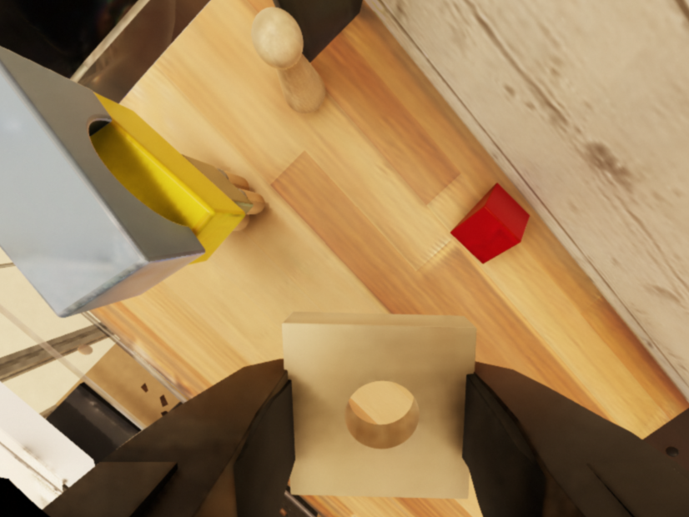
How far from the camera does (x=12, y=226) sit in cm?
8.7

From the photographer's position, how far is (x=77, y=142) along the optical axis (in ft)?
0.294

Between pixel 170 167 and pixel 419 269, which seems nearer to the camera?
pixel 170 167

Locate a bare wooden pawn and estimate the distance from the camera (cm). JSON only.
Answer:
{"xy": [269, 41], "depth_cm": 13.1}

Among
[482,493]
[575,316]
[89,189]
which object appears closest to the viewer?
[482,493]

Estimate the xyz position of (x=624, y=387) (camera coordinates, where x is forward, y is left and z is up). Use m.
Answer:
(0.186, -0.190, -0.087)

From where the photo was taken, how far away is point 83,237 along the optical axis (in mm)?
85

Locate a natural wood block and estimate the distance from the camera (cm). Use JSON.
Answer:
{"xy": [379, 353], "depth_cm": 6.7}

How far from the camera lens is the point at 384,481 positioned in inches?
2.76

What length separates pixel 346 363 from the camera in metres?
0.068

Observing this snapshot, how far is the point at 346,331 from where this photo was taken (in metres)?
0.067

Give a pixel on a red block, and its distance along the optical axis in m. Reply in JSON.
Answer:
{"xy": [489, 219], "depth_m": 0.168}

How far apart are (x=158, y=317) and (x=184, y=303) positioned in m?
0.019

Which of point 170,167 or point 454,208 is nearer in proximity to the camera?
point 170,167

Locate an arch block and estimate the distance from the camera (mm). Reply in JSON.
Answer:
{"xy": [40, 133], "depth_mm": 84}

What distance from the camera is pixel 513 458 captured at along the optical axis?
4.1 cm

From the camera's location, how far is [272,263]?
0.202 meters

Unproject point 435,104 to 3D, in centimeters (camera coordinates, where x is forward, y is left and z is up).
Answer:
(18.2, -5.4, 8.8)

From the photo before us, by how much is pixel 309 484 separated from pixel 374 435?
0.061 ft

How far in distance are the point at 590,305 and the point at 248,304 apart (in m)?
0.219

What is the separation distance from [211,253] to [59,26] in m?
0.238
